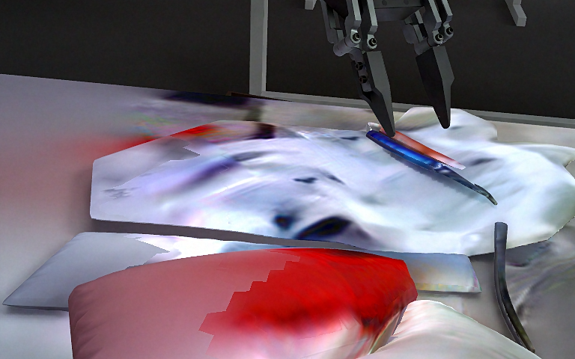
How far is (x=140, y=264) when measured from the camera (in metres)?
0.393

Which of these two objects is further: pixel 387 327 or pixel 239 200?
pixel 239 200

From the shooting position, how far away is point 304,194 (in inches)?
17.95

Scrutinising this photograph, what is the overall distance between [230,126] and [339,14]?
0.114 metres

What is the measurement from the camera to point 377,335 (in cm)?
32.1

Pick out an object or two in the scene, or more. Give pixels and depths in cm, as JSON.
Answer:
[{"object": "tweezers", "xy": [503, 301], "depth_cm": 40.0}, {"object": "thread snips", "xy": [412, 155], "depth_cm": 51.4}]

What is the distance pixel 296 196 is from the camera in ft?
1.480

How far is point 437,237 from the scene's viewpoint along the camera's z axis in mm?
453

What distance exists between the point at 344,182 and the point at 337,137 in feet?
0.227

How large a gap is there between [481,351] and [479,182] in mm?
229

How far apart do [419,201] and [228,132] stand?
14.7 centimetres

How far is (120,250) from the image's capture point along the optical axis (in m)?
0.404

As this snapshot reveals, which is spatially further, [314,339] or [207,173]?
[207,173]

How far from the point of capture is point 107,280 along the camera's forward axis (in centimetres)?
28.4

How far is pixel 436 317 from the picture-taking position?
30.9 cm

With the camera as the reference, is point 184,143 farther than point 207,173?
Yes

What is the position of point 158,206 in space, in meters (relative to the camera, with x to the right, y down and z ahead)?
(-0.077, 0.016, 0.438)

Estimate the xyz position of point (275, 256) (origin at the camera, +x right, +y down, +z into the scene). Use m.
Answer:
(-0.005, 0.034, 0.324)
